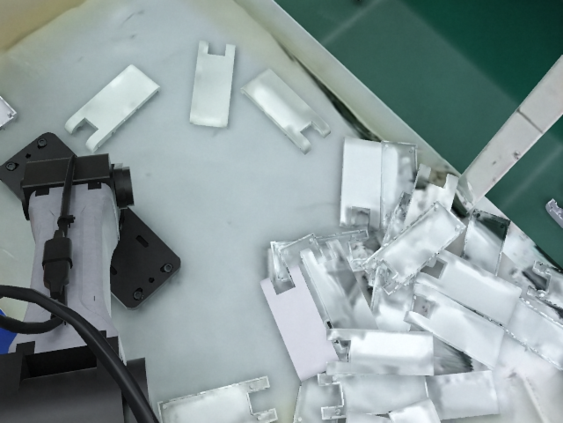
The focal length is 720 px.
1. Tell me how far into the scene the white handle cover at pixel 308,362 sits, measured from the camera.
67.4 centimetres
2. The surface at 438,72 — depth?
86.8 centimetres
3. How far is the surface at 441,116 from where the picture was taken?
84.6 centimetres
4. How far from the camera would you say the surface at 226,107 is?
77.8 centimetres
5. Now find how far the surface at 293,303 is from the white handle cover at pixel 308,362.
5.7 centimetres
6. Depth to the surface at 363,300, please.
69.7 centimetres
